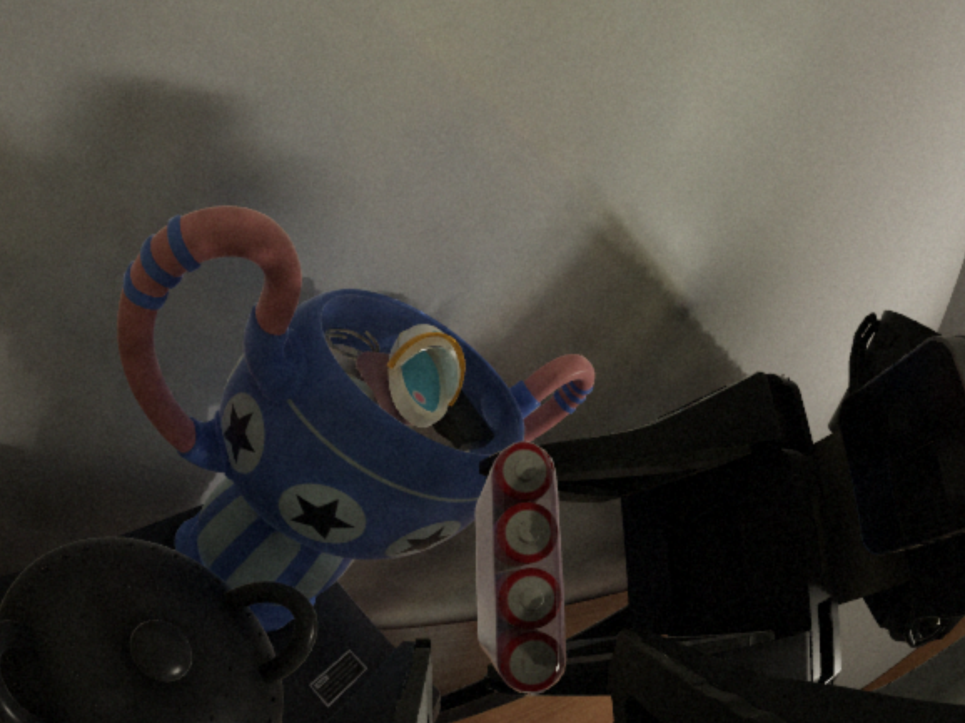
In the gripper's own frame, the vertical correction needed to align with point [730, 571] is 1.5 centimetres down.
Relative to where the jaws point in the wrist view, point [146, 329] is 5.6 centimetres up.
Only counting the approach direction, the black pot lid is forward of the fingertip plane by 2.9 centimetres.
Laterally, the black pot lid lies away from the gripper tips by 11.5 centimetres to the left.
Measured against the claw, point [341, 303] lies left.
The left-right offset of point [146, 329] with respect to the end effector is 11.6 centimetres to the left.
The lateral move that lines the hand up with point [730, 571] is 7.0 centimetres to the right.
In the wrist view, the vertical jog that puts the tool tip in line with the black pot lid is 5.7 centimetres down.
